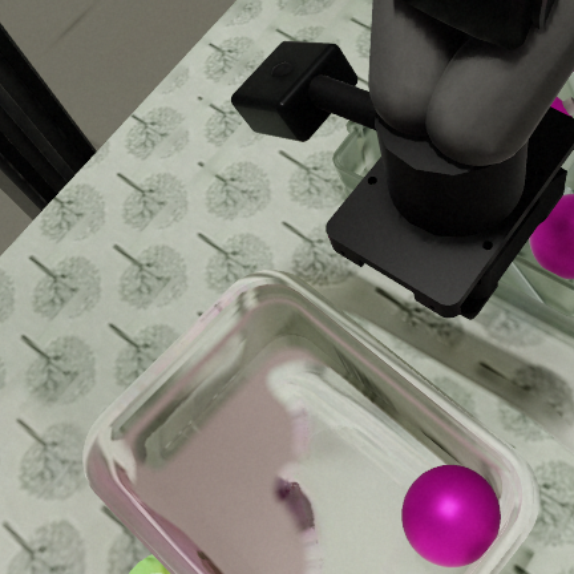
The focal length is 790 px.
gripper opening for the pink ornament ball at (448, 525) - 55 mm
